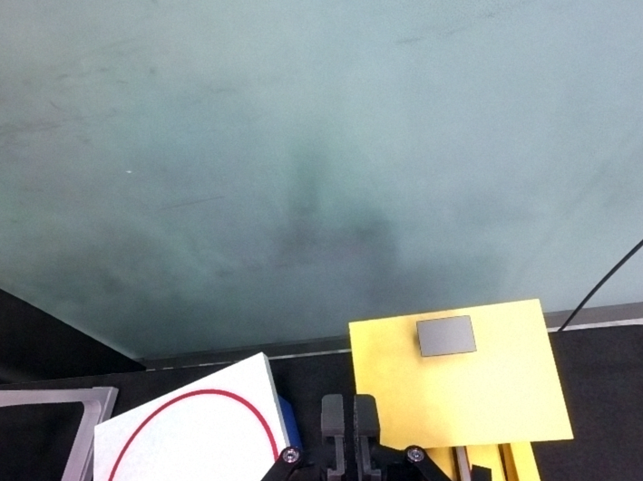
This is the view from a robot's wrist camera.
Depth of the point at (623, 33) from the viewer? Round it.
About 0.45 m.
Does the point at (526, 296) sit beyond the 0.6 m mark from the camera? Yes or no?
Yes.
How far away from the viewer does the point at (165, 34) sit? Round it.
About 0.46 m.
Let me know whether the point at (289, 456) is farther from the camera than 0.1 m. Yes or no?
Yes.
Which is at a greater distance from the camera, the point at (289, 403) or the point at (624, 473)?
The point at (289, 403).
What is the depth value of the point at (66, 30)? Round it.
About 0.45 m.
